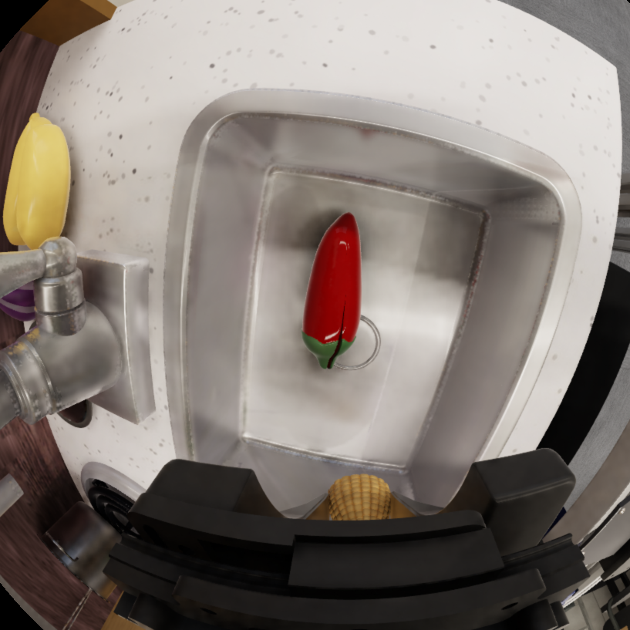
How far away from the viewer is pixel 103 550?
0.157 m

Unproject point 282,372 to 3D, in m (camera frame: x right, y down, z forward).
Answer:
(-0.023, 0.040, 0.203)

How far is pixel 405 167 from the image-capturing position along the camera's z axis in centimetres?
12.8

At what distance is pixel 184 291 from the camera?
12.4 centimetres

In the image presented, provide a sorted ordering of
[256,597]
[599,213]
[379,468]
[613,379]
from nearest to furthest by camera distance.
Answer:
[256,597] < [599,213] < [379,468] < [613,379]

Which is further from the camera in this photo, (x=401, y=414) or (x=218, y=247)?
(x=401, y=414)

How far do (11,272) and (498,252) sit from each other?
0.225 meters

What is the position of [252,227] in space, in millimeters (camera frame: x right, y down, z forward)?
(-38, -53, 170)

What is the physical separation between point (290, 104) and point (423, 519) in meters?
0.130

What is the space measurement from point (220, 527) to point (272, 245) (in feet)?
0.540

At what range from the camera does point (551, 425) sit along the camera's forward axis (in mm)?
311

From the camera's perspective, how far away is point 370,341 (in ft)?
0.616

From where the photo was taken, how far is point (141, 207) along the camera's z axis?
119 millimetres

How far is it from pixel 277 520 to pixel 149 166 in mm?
146

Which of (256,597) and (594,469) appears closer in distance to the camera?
(256,597)

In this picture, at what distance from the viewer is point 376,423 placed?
204 millimetres

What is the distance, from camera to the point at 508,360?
4.70 inches
